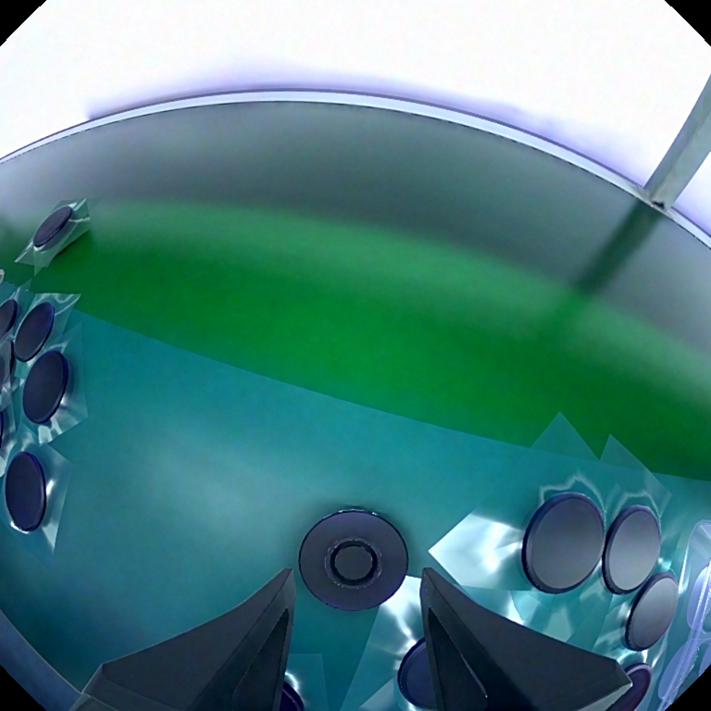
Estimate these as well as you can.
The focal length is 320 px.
Query: The thick black disc at (339, 556) — depth? Give it in millimeters. Use a full sentence.
Result: The thick black disc at (339, 556) appears at a camera distance of 138 millimeters.
Query: Estimate how far the dark round disc at (33, 473) lies from the thick black disc at (339, 556) in the physical scene. Give it in millimeters. Use a full sentence.
Result: The actual distance between the thick black disc at (339, 556) and the dark round disc at (33, 473) is close to 226 millimeters.
Query: From this vantage point, how far off is the dark round disc at (33, 473)? Give it in millimeters. Use a full sentence.
Result: Looking through the camera, the dark round disc at (33, 473) is about 141 millimeters away.
Query: Report the depth value at the wrapped black disc at (528, 542). Give it in millimeters. Use a full sentence.
Result: In this image, the depth of the wrapped black disc at (528, 542) is roughly 139 millimeters.
Query: Which would the camera see as farther away: the surface at (624, 408) or the surface at (223, 152)? Use a full sentence.
Result: In this photo, of the surface at (624, 408) and the surface at (223, 152), the more distant one is the surface at (223, 152).
Query: Distance of the wrapped black disc at (528, 542) relative to the surface at (262, 494)? Give it in millimeters. Use a full sentence.
Result: The actual distance between the surface at (262, 494) and the wrapped black disc at (528, 542) is close to 149 millimeters.
Query: Distance from the surface at (454, 232) to the surface at (428, 205)? Give it in millimeters. Reply in plain English.
Result: Straight-line distance, the surface at (428, 205) to the surface at (454, 232): 39 millimeters.
Query: What depth would a depth sensor at the camera report for the surface at (428, 205)? Give it in millimeters. Use a full sentence.
Result: The depth of the surface at (428, 205) is 264 millimeters.
